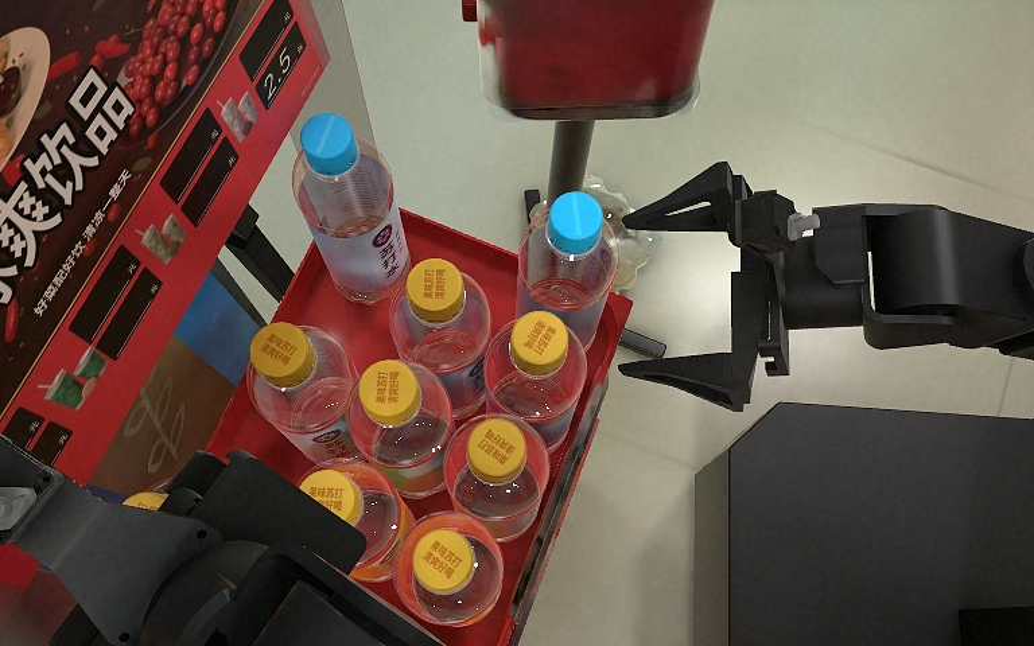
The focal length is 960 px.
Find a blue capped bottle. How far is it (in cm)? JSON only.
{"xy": [350, 226], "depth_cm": 57.5}
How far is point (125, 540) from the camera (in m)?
0.314
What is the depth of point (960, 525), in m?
1.132
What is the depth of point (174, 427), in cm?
69.9
